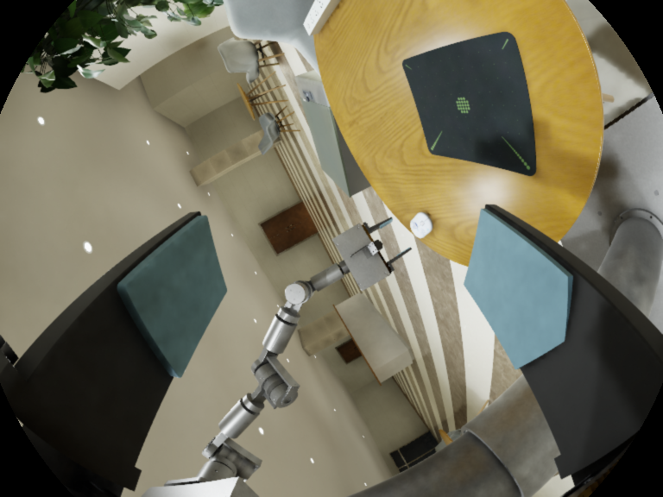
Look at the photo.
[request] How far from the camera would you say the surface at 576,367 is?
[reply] Roughly 2.7 cm
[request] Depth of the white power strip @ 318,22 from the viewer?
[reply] Roughly 44.9 cm
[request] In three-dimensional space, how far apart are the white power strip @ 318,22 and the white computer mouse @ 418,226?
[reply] Roughly 62.1 cm
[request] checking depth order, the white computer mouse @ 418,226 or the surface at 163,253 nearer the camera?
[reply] The surface at 163,253
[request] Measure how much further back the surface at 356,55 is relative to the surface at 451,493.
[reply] Roughly 32.4 cm
